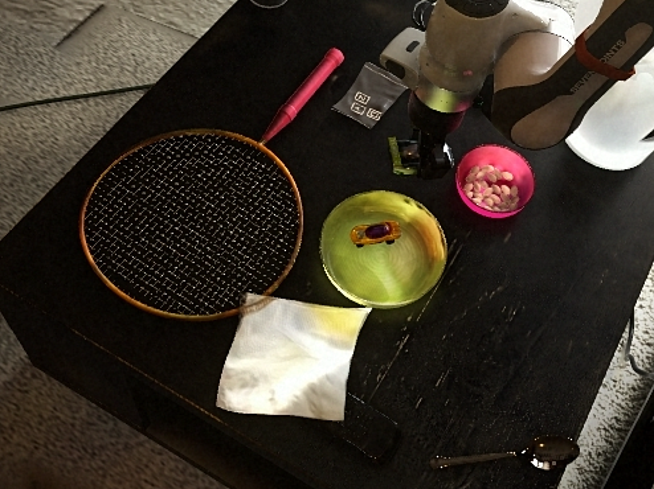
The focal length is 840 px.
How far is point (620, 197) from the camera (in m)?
1.341
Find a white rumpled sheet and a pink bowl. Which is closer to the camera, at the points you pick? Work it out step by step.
White rumpled sheet: at (273, 379), depth ≈ 106.9 cm
Pink bowl: at (483, 157), depth ≈ 131.5 cm
Compare the depths: 106.9 < 131.5
Closer to the camera: white rumpled sheet
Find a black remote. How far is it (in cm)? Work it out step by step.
Pixel: (377, 436)
Edges: (341, 443), (366, 404)
Apparent size = √((366 - 341)² + (443 - 404)²) = 46 px
True size ≈ 5.8 cm
Depth = focal length × true size / apparent size = 840 × 5.8 / 46 = 105.9 cm
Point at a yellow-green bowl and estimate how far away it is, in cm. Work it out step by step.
Pixel: (363, 283)
Edges: (338, 204), (426, 292)
Apparent size = √((426 - 338)² + (292 - 204)²) = 124 px
True size ≈ 17.8 cm
Depth = focal length × true size / apparent size = 840 × 17.8 / 124 = 120.6 cm
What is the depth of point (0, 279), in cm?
110.1
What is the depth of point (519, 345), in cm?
117.8
